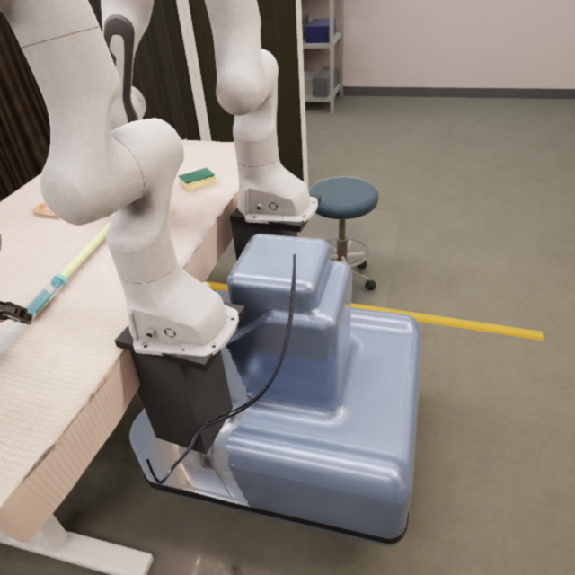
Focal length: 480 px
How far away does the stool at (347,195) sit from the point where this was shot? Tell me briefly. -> Approximately 1.918 meters.
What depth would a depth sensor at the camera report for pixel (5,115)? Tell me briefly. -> 1.889 meters from the camera.
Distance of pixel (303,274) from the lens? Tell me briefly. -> The depth is 1.040 meters.
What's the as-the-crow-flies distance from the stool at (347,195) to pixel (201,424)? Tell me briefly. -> About 1.171 meters.
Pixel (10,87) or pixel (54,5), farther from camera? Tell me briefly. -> Farther: pixel (10,87)
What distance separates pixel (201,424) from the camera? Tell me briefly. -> It's about 1.066 meters away.
